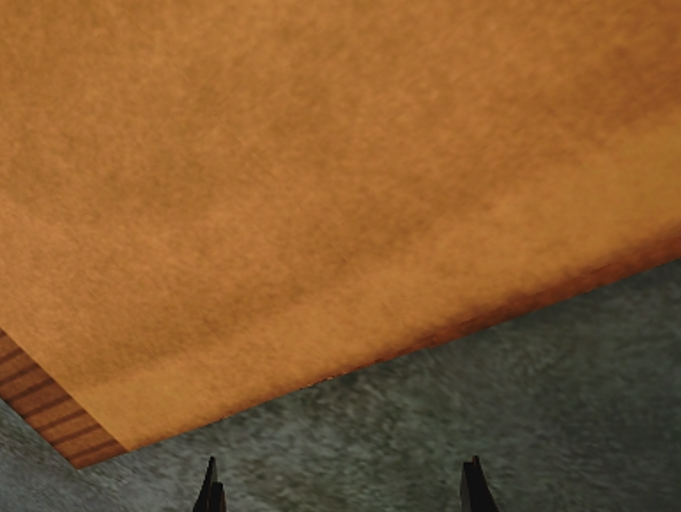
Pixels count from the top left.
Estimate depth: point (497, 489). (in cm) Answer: About 28.1 cm from the camera.
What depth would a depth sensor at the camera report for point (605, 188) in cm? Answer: I'd estimate 19.5 cm.
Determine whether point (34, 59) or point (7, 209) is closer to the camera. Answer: Looks like point (34, 59).
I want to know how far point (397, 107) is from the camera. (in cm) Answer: Its depth is about 20.0 cm.
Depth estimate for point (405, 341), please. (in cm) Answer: It's roughly 24.2 cm from the lens.
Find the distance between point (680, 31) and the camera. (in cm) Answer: 17.0 cm from the camera.
